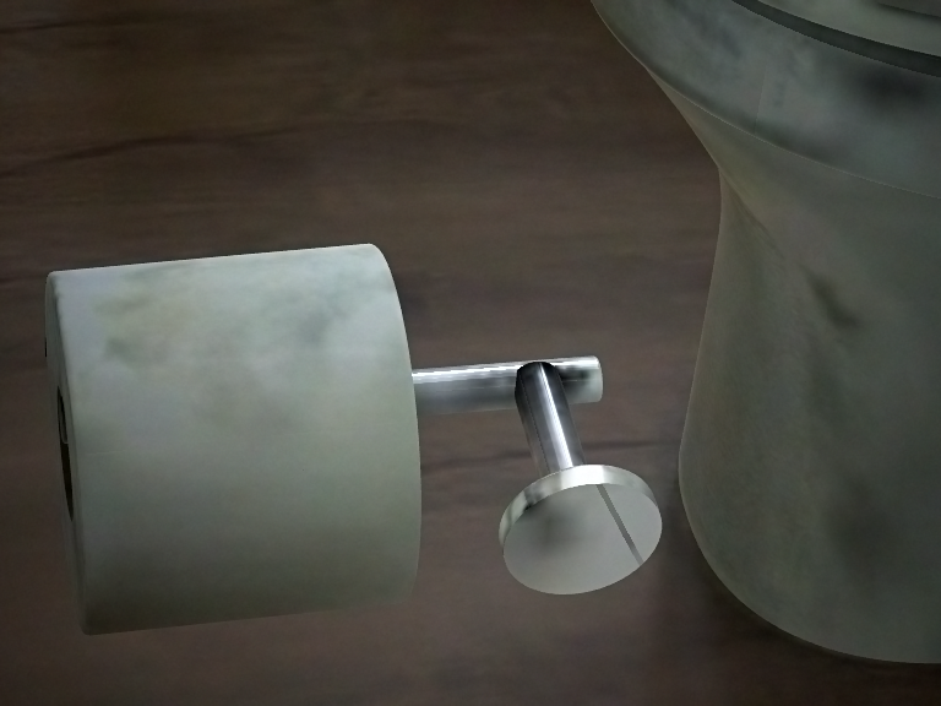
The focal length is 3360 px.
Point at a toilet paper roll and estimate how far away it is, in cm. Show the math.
Location: (260, 510)
Endpoints: (217, 257), (253, 617)
Apparent span = √((253 - 217)² + (617 - 257)²) = 362 px
Actual span ≈ 11.3 cm
Distance = focal length × actual span / apparent span = 3360 × 11.3 / 362 = 104.9 cm
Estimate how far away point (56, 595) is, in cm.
166.3
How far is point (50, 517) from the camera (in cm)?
169.9
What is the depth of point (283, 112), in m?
1.943
